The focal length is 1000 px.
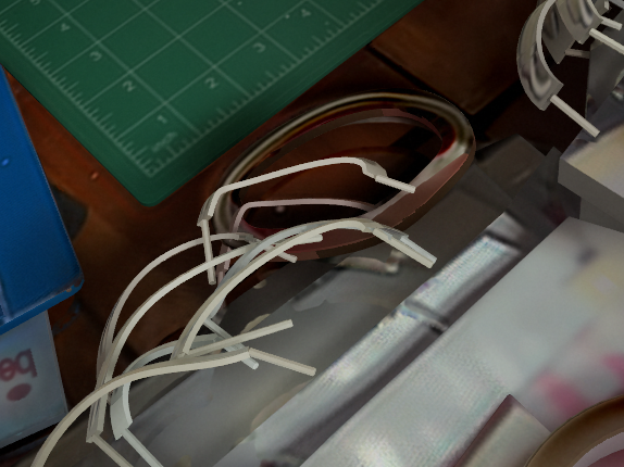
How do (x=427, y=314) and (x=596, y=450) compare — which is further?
(x=427, y=314)

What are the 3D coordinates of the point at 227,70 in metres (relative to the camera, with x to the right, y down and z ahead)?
(-0.034, -0.067, 0.410)

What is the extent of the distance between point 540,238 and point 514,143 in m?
0.06

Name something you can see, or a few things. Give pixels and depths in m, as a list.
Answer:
- tape roll [459,135]: 0.343 m

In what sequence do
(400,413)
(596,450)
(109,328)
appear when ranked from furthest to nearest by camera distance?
1. (109,328)
2. (400,413)
3. (596,450)

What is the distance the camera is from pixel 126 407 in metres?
0.29

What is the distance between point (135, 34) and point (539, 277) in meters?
0.22

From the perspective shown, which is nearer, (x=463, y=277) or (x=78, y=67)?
(x=463, y=277)

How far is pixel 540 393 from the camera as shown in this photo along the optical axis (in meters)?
0.27

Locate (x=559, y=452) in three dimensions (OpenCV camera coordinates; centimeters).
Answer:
(6.0, 5.3, 24.2)

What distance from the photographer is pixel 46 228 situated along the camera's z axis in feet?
1.22

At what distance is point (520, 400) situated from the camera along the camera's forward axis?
27.0 cm

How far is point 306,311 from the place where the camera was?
31.8 centimetres

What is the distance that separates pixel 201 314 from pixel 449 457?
0.267 ft

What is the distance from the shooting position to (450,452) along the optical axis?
0.870ft

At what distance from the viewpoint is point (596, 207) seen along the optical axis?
294 mm

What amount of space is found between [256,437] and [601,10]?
0.18m

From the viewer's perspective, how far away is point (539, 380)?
272 millimetres
